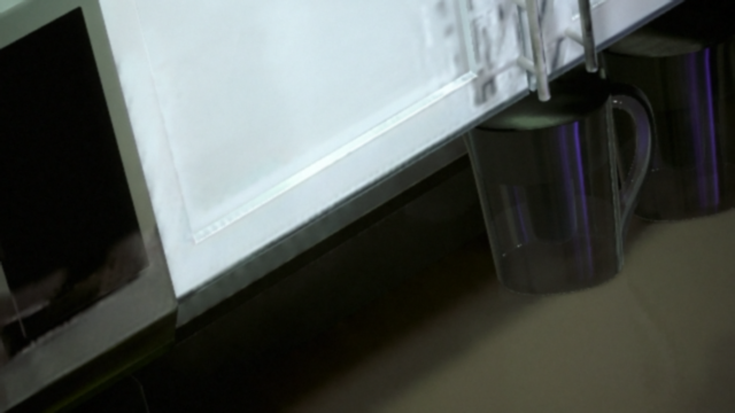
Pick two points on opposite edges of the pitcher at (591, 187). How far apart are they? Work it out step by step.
Real span ~ 18.9 cm
Edges: (483, 215), (650, 173)
Span in the image = sqrt((650 - 483)**2 + (215 - 173)**2) = 172 px
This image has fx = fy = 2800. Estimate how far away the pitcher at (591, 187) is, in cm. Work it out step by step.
Distance from the camera = focal length * real span / span in the image = 2800 * 18.9 / 172 = 307.7 cm
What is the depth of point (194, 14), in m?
2.398
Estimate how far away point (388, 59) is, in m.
2.569
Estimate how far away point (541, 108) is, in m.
2.977
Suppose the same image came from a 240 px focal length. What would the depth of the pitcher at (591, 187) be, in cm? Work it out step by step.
Distance from the camera = focal length * real span / span in the image = 240 * 18.9 / 172 = 26.4 cm
